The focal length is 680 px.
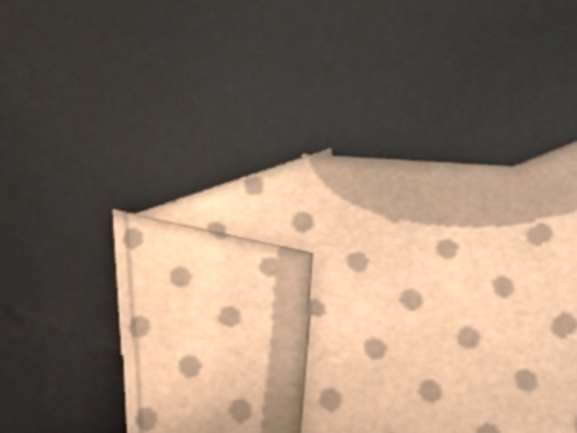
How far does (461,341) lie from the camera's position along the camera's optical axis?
0.272 metres

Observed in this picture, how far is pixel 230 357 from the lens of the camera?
263mm

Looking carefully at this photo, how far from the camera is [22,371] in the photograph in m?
0.267

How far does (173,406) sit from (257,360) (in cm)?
3.7

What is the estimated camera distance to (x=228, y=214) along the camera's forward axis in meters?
0.282

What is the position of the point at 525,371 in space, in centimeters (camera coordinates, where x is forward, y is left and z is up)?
(27.0, -8.9, -5.9)

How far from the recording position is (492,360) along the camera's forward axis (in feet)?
0.889

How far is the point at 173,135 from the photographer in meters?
0.295

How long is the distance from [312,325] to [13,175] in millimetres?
144

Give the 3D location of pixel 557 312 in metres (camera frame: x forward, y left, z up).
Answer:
(0.276, -0.103, -0.037)

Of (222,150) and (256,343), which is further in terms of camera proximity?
(222,150)

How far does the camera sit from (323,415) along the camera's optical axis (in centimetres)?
26.3

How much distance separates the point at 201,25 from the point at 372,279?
0.138 metres

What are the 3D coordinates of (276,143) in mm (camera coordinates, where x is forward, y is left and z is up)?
(295, 6, 32)

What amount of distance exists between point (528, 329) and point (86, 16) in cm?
23.3

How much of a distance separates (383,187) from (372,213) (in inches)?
0.48

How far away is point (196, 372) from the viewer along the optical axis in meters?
0.261

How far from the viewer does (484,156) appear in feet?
0.973

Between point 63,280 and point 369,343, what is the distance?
12.7 cm
